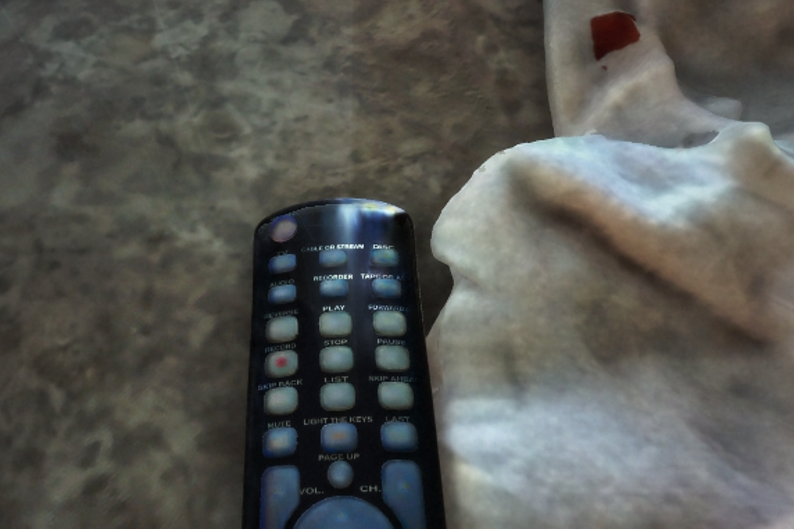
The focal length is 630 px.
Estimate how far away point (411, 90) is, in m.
0.235
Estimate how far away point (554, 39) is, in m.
0.223
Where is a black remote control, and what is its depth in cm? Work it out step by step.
Location: (311, 282)
Endpoints: (248, 363), (428, 363)
Apparent span = 428 − 248 = 180 px
Physical span ≈ 4.8 cm
Depth = focal length × physical span ÷ apparent span = 630 × 4.8 ÷ 180 = 16.8 cm
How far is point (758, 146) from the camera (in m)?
0.151
